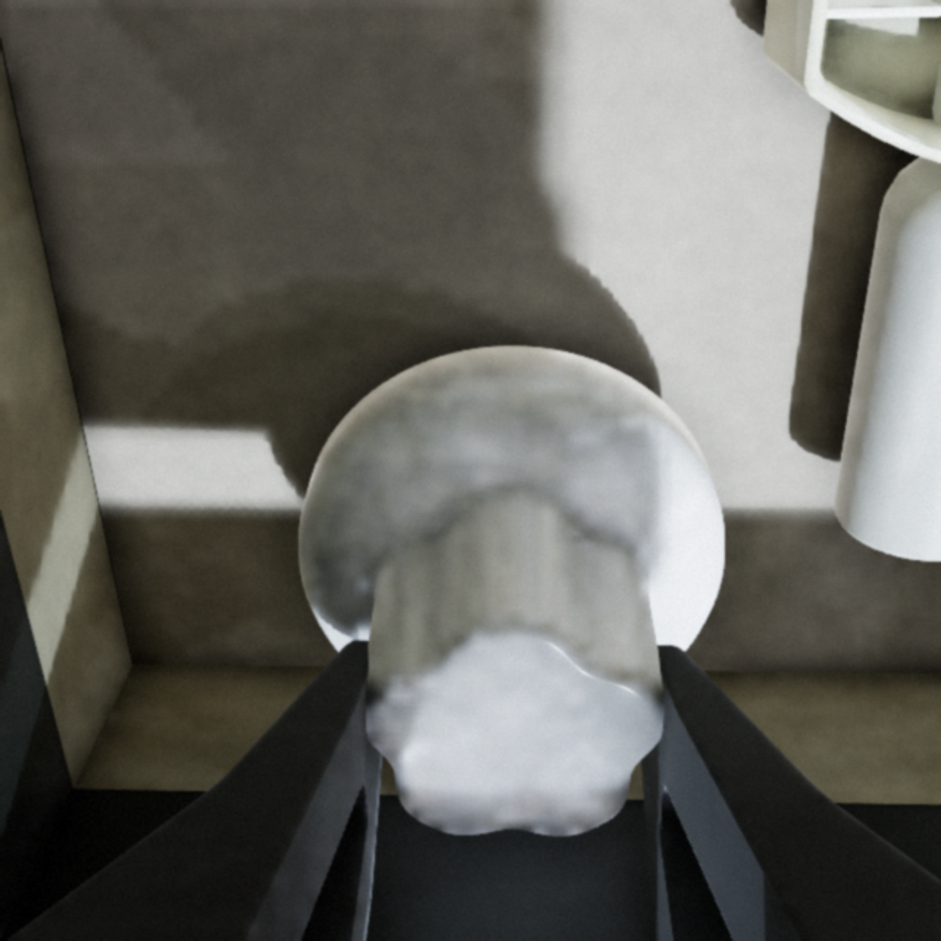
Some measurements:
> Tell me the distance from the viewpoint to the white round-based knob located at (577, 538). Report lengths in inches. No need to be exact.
4 in
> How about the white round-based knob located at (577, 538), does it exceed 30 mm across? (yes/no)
yes
